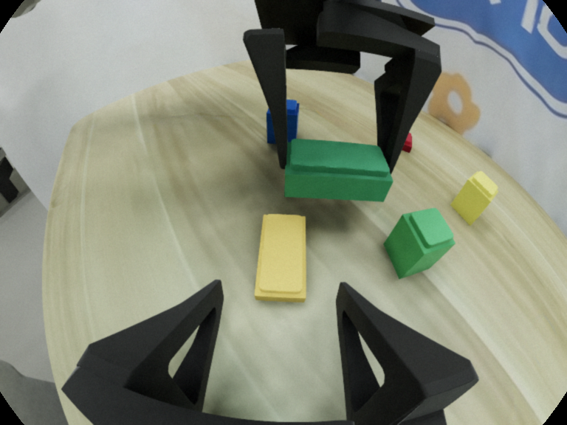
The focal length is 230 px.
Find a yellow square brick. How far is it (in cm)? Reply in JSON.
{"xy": [475, 193], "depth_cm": 16.6}
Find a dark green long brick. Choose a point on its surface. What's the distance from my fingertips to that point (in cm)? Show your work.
Where the fingertips would meet: pixel (279, 291), depth: about 11.3 cm
Dark green long brick: pixel (321, 172), depth: about 12.6 cm
Forward = object depth - fingertip depth = 12.6 - 11.3 = 1.3 cm
Right of the fingertips: about 2.3 cm
Down from the fingertips: about -6.3 cm
Total distance = sqrt(forward^2 + right^2 + down^2) = sqrt(1.3^2 + 2.3^2 + (-6.3)^2) = 6.8 cm
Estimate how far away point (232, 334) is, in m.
0.13
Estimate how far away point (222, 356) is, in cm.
11.7
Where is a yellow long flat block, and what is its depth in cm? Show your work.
Location: (289, 272)
Opposite edges: (258, 256), (305, 259)
Apparent span = sqrt((305 - 258)^2 + (259 - 256)^2) = 47 px
Actual span: about 3.1 cm
Distance = focal length * actual span / apparent span = 230 * 3.1 / 47 = 15.2 cm
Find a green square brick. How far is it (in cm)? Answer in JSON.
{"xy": [424, 232], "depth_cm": 12.5}
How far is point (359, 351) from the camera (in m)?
0.09
